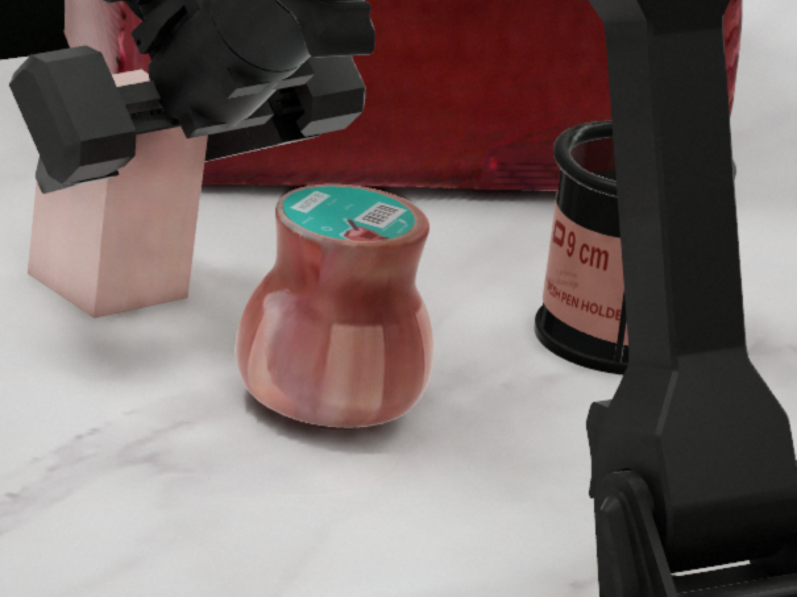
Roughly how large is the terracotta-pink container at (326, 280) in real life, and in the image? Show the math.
Physical size ≈ 12.0 cm
Edges: (333, 184), (333, 429)
Apparent size = 429 − 184 = 245 px
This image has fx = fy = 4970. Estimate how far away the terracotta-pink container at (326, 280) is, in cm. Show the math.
Depth = focal length × physical size ÷ apparent size = 4970 × 12.0 ÷ 245 = 243.4 cm
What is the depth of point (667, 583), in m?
2.059
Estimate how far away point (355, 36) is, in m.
2.332
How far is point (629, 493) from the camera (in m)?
2.074
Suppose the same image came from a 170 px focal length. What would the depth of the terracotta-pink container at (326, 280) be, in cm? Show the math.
Depth = focal length × physical size ÷ apparent size = 170 × 12.0 ÷ 245 = 8.3 cm
